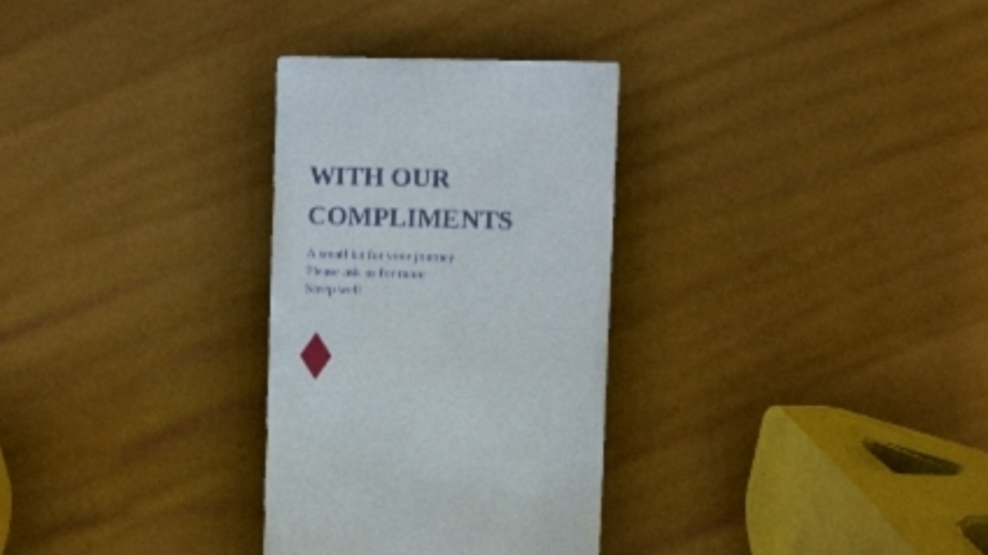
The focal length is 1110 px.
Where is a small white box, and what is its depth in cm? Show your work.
Position in the image: (499, 514)
Opposite edges: (268, 351), (607, 360)
Size in pixels = sqrt((607 - 268)**2 + (360 - 351)**2) = 339 px
Physical size ~ 2.9 cm
Depth = focal length * physical size / size in pixels = 1110 * 2.9 / 339 = 9.5 cm
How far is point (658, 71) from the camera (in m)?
0.108
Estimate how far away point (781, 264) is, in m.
0.108
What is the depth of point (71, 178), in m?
0.109
